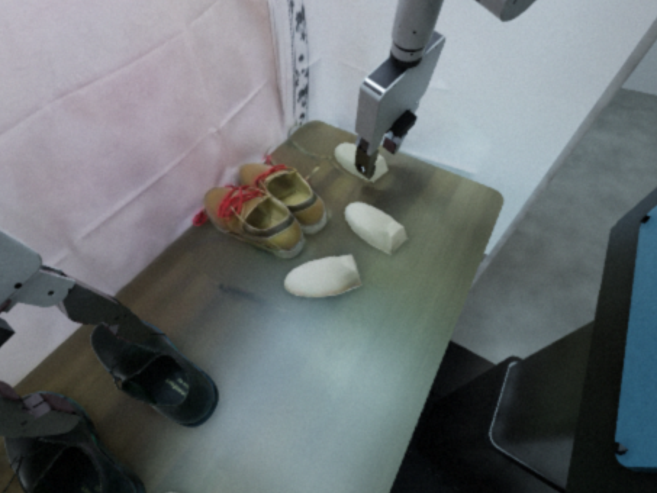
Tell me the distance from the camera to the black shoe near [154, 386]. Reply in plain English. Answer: The distance between the lens and the black shoe near [154, 386] is 54.6 cm.
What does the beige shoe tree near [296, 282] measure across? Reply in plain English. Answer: To grasp the beige shoe tree near [296, 282], the gripper must open about 7.0 cm.
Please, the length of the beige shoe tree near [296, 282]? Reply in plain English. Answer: At full length, the beige shoe tree near [296, 282] measures close to 14.8 cm.
